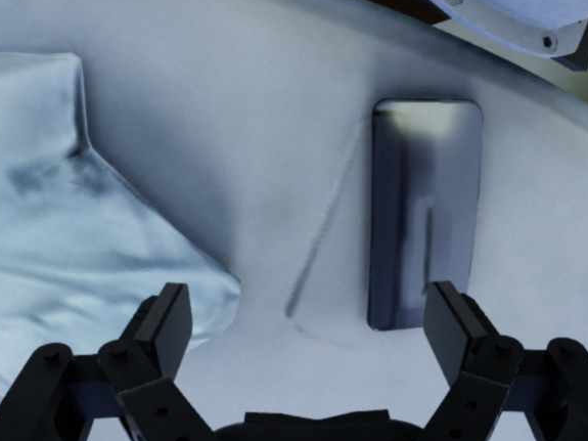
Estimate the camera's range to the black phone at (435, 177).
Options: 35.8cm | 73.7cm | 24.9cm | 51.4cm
24.9cm
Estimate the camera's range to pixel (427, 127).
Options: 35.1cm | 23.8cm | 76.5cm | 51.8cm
23.8cm
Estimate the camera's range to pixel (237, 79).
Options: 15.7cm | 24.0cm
24.0cm
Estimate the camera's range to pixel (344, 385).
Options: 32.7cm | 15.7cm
32.7cm
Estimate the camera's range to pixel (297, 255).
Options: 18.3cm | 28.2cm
28.2cm
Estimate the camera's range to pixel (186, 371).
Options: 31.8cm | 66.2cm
31.8cm
